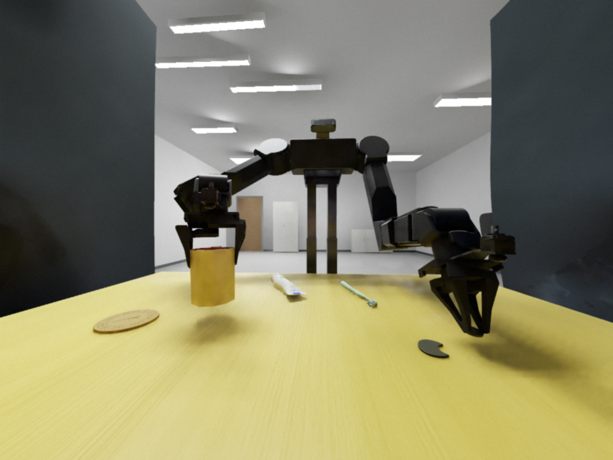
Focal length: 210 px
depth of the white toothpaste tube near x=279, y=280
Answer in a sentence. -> It's about 62.1 cm away.
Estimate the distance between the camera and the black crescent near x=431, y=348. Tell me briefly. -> About 31.4 cm.
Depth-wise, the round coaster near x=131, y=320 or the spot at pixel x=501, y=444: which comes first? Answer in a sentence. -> The nearer one is the spot at pixel x=501, y=444.
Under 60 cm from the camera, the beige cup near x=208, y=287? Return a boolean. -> true
